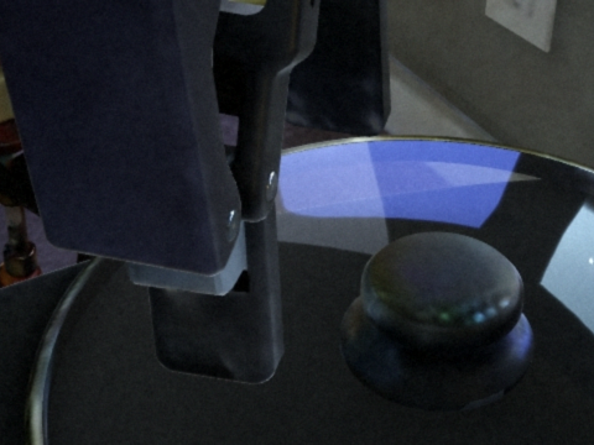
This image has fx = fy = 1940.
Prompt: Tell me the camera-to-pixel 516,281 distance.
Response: Around 0.614 m.

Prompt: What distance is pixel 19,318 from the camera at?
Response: Somewhere near 0.680 m.

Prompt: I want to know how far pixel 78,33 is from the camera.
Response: About 0.253 m.

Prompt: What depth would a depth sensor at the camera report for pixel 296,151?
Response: Depth: 0.735 m.

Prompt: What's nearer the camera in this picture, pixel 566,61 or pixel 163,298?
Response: Pixel 163,298 is nearer the lens.

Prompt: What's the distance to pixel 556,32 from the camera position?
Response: Its depth is about 1.650 m.

